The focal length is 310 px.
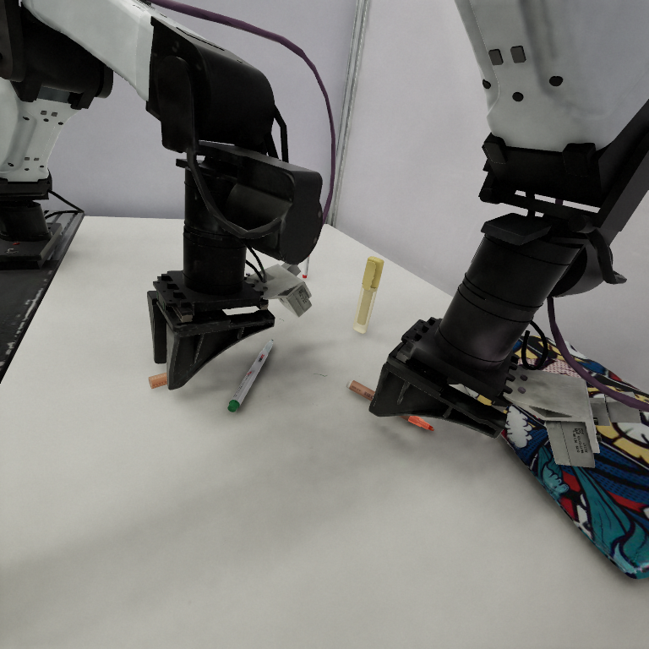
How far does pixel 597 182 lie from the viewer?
162 mm

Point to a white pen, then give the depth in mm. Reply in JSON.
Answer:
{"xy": [236, 403], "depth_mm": 310}

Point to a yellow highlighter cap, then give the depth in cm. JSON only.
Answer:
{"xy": [371, 275], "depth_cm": 42.9}

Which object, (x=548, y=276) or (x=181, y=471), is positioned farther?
(x=181, y=471)

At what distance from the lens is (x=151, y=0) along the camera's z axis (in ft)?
0.777

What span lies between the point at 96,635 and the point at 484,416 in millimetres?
273

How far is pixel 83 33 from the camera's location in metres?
0.258

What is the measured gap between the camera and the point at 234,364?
0.376 metres

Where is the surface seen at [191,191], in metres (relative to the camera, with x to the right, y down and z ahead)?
(-0.109, -0.109, 0.253)

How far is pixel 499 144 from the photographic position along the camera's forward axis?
0.180m

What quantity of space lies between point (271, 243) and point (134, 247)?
0.568 metres

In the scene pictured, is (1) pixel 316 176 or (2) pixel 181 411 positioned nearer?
(1) pixel 316 176

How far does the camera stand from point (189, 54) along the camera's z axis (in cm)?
20.3

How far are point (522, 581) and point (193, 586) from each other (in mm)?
223

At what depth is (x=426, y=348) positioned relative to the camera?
25.5 cm

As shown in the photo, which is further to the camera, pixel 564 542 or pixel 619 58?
pixel 564 542

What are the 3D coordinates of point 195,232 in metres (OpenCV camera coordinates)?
(-0.110, -0.079, 0.266)

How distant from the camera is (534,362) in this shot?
39.8cm

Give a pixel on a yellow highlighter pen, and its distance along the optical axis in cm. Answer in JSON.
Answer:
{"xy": [363, 317], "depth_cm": 46.5}

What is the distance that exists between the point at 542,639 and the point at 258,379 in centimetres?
30.1
